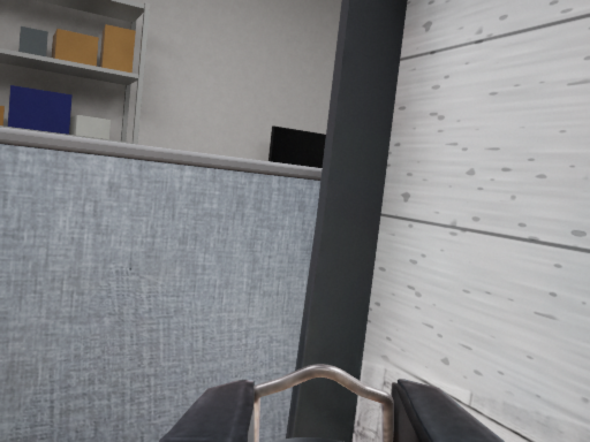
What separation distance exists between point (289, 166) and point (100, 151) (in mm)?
137

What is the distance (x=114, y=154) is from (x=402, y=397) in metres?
0.280

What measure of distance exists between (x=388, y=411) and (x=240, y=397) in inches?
1.44

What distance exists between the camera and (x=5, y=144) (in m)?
0.324

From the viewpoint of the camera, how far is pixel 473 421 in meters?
0.112

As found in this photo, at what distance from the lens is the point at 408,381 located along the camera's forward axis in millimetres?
135

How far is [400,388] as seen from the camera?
0.434 ft

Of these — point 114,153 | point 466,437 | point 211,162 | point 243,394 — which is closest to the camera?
point 466,437

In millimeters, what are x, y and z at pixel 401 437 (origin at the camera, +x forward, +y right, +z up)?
(125, 25, -50)

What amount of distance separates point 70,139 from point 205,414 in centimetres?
27.1

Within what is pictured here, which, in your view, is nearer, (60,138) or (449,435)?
(449,435)

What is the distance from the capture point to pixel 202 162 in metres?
0.380

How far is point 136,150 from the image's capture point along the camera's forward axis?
1.174 feet

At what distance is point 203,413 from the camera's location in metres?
0.115

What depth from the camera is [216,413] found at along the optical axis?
0.115 m

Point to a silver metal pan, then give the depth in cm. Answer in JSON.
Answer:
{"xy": [335, 376], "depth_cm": 12.7}

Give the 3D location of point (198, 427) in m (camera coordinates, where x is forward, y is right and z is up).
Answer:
(0.109, -0.020, -0.042)

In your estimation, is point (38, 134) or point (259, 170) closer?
point (38, 134)
